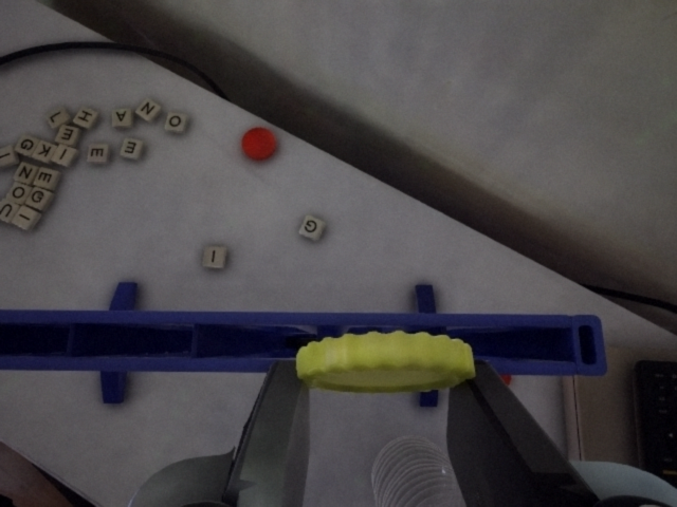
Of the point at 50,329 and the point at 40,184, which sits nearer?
the point at 50,329

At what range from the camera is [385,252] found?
368 mm

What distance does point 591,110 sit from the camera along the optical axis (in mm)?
246

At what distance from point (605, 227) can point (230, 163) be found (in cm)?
33.8

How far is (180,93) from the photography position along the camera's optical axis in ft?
1.326

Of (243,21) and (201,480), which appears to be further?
(243,21)

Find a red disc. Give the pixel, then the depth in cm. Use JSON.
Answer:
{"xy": [256, 148], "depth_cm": 38.4}

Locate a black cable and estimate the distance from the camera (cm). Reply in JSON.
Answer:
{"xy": [2, 59], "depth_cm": 40.3}

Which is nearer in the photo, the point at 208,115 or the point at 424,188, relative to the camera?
the point at 208,115

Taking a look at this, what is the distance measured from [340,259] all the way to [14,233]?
0.302 meters

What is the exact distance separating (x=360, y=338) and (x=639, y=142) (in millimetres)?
270

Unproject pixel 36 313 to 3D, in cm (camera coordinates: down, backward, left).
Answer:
(1.7, -11.2, 8.4)

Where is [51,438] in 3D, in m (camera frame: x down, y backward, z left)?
(0.154, -0.334, 0.238)

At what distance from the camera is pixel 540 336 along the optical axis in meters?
0.129

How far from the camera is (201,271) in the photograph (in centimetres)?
36.5

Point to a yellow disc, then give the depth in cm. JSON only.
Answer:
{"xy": [410, 362], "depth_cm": 6.1}

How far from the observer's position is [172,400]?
341 mm

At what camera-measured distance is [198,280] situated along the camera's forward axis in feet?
1.190

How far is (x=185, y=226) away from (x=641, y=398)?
1.286 feet

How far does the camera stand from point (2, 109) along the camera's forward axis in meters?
0.401
